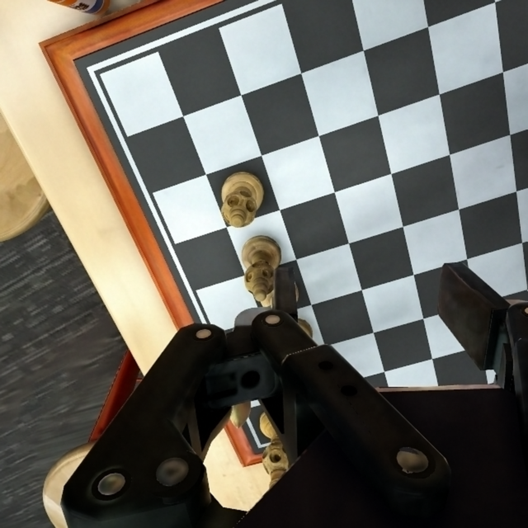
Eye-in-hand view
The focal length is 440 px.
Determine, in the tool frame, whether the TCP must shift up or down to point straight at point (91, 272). down
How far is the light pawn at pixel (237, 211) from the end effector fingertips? 4 inches
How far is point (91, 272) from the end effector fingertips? 10 inches
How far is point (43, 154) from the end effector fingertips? 10 inches
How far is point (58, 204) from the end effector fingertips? 10 inches
